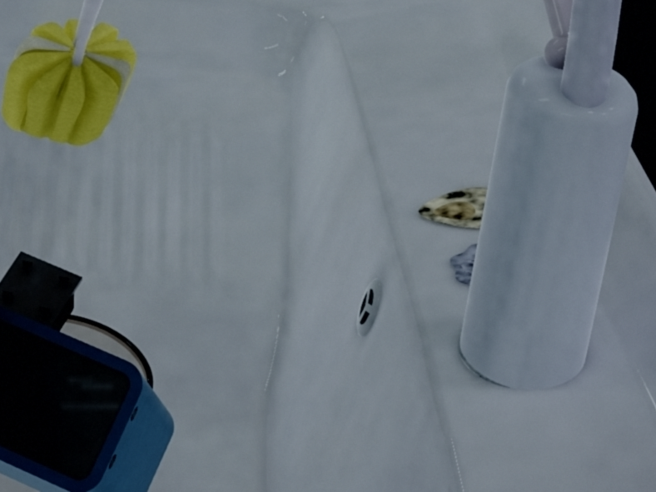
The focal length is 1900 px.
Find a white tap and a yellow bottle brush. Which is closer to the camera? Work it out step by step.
White tap: pixel (535, 276), depth ≈ 70.2 cm
Yellow bottle brush: pixel (47, 80), depth ≈ 88.2 cm
Comparison: 70.2 < 88.2
Answer: white tap
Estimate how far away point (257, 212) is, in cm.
101.2
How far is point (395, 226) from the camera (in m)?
0.854
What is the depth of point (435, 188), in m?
0.881
